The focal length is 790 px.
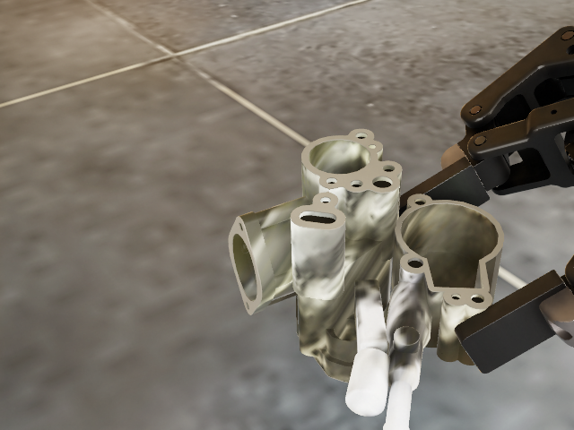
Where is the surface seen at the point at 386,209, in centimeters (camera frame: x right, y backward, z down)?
(3.5, -28.1, -0.2)

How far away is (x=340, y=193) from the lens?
281 millimetres

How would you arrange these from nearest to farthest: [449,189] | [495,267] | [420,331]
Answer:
[420,331], [495,267], [449,189]

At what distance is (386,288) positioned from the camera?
307mm

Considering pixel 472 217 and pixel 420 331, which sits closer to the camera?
pixel 420 331

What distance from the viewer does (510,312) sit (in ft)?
0.821

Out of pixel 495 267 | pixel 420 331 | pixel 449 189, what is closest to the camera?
pixel 420 331

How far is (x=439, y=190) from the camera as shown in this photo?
1.002 feet

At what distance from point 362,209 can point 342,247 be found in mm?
21

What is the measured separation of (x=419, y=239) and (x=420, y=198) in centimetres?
1.7

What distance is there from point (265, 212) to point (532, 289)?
3.85 inches

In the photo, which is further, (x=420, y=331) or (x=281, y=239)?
(x=281, y=239)

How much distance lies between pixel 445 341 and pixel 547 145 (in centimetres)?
8.4

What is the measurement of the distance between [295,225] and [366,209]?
0.105 ft

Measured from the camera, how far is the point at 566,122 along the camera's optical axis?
0.283 meters

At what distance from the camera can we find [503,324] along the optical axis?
253 mm

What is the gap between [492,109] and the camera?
31.3 cm

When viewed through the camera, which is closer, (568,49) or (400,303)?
(400,303)

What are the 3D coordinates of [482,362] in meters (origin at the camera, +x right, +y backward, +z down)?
(0.065, -0.262, 0.049)

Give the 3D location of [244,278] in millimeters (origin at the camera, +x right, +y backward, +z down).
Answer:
(-17, -316, 25)

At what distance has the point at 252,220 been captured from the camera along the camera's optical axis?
28.8 cm

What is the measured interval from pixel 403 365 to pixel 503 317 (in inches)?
1.41

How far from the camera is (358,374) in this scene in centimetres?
24.4
